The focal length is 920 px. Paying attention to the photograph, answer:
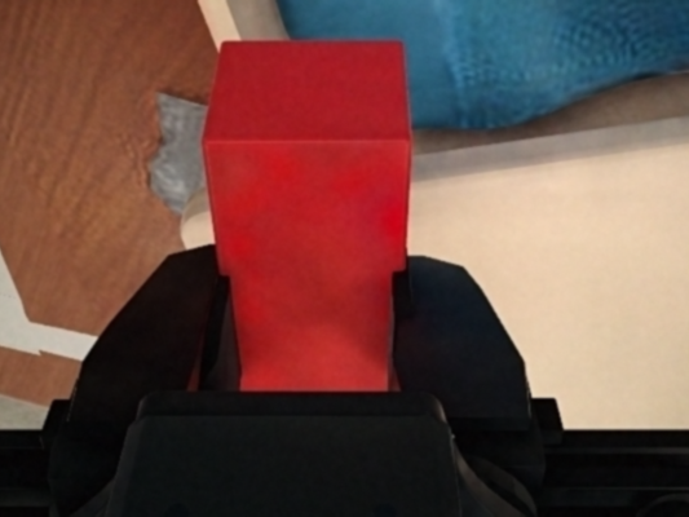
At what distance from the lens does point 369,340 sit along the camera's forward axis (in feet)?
0.481

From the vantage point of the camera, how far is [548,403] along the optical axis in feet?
0.391

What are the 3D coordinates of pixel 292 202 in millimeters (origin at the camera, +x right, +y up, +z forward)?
(-7, 8, 127)

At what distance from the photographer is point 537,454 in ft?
0.344

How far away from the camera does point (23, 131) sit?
0.974 feet

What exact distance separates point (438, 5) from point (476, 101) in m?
0.027

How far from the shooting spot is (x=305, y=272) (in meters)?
0.136

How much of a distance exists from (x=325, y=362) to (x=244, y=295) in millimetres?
20

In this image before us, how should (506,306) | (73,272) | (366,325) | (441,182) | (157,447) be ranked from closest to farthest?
(157,447)
(366,325)
(441,182)
(506,306)
(73,272)

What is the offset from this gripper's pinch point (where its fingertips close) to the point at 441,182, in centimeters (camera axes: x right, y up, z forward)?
(2.4, 1.9, 2.6)

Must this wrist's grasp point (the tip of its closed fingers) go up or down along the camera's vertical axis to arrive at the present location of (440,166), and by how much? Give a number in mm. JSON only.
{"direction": "up", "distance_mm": 23}

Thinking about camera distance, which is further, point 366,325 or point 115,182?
point 115,182

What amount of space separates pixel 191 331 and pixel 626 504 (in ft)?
0.194

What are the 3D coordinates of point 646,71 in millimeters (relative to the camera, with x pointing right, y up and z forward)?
(73, 45, 222)

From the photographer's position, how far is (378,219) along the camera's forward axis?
129 mm

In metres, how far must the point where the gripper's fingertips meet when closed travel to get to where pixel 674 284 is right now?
0.087

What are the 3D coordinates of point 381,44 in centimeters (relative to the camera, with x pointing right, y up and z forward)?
(0.6, 3.2, 13.8)

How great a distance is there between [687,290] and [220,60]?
11.7cm

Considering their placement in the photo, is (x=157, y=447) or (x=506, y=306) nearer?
(x=157, y=447)

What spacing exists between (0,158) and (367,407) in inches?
10.11

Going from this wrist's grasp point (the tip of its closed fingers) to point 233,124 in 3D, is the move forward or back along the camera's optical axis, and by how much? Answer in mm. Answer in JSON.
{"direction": "back", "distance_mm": 31}

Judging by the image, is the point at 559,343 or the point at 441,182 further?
the point at 559,343

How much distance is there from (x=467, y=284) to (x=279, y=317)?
30 mm

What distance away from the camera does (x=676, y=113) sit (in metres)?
0.218

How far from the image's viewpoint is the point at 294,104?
0.126m

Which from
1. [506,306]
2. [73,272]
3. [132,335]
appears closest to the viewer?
[132,335]

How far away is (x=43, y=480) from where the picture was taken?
112mm
